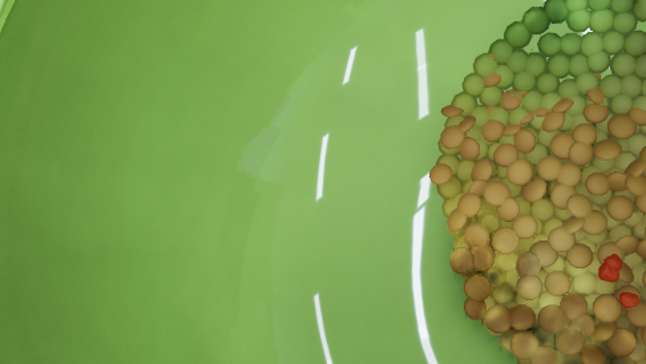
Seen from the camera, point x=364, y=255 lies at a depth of 18cm.
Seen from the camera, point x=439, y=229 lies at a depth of 18cm.
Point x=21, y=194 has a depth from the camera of 14cm.
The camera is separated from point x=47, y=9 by 13cm.
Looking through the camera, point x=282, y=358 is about 17cm away.
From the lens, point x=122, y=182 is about 16cm away.
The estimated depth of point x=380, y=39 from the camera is 18cm.
